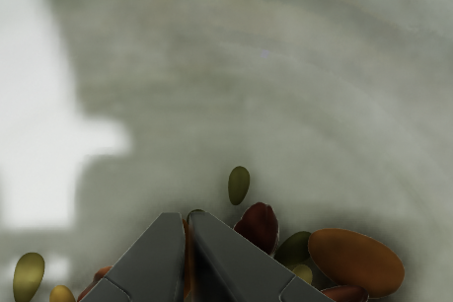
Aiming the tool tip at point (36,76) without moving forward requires 0.031m left and 0.032m up.
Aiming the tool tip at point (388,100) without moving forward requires 0.043m right and 0.028m up.
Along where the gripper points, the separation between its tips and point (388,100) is 0.007m.
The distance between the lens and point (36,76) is 0.112m.
